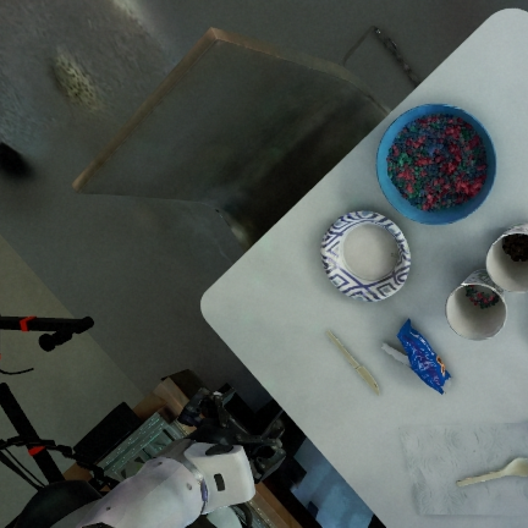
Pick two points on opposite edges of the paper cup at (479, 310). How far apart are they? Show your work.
Actual size ≈ 9.0 cm
Edge pixels: (457, 286), (499, 332)
Apparent size = √((499 - 457)² + (332 - 286)²) = 62 px
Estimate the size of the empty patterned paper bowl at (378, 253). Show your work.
Actual size ≈ 15.1 cm
Edge pixels: (344, 214), (386, 296)
Apparent size = √((386 - 344)² + (296 - 214)²) = 92 px
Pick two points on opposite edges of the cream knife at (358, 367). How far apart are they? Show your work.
Actual size ≈ 13.9 cm
Edge pixels: (327, 330), (378, 390)
Apparent size = √((378 - 327)² + (390 - 330)²) = 79 px
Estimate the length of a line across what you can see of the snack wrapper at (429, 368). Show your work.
Actual size ≈ 12.6 cm
Edge pixels: (397, 335), (448, 388)
Apparent size = √((448 - 397)² + (388 - 335)²) = 74 px
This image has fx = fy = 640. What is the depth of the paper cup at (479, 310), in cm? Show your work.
Depth = focal length · actual size / apparent size = 640 · 9.0 / 62 = 92.9 cm
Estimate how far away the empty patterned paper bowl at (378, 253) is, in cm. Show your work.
Depth = focal length · actual size / apparent size = 640 · 15.1 / 92 = 105.0 cm
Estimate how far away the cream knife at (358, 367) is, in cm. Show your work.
Depth = focal length · actual size / apparent size = 640 · 13.9 / 79 = 112.6 cm
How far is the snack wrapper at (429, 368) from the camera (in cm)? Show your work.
Depth = focal length · actual size / apparent size = 640 · 12.6 / 74 = 109.0 cm
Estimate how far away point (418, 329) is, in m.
1.072
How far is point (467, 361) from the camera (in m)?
1.060
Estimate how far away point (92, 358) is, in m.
2.345
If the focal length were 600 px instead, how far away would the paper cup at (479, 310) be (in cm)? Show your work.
Depth = focal length · actual size / apparent size = 600 · 9.0 / 62 = 87.1 cm
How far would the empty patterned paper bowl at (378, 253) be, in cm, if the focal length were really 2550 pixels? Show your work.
Depth = focal length · actual size / apparent size = 2550 · 15.1 / 92 = 418.5 cm
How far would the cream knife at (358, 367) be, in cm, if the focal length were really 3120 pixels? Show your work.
Depth = focal length · actual size / apparent size = 3120 · 13.9 / 79 = 549.0 cm
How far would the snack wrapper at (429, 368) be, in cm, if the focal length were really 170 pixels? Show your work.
Depth = focal length · actual size / apparent size = 170 · 12.6 / 74 = 28.9 cm
